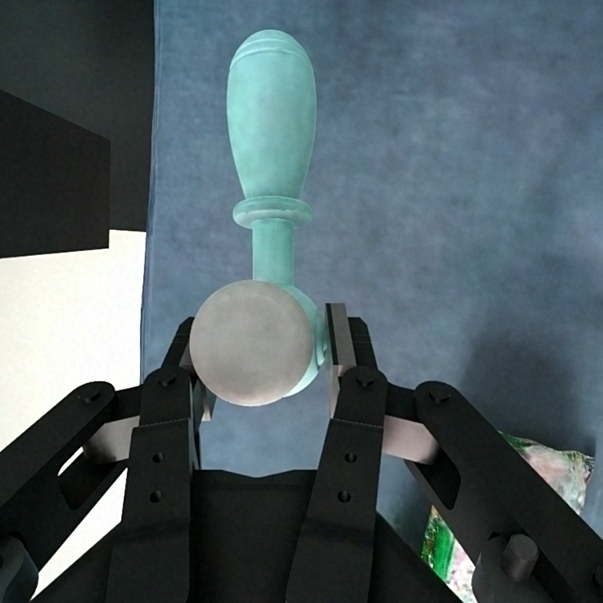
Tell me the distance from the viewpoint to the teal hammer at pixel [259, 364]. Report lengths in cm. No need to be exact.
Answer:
Roughly 11 cm.
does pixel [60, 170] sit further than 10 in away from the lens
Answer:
yes
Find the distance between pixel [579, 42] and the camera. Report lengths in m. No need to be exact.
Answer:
Roughly 0.23 m.
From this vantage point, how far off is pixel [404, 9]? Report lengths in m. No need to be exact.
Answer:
Maybe 0.23 m.
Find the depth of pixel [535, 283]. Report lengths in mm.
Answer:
Approximately 255 mm.
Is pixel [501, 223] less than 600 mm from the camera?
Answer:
yes
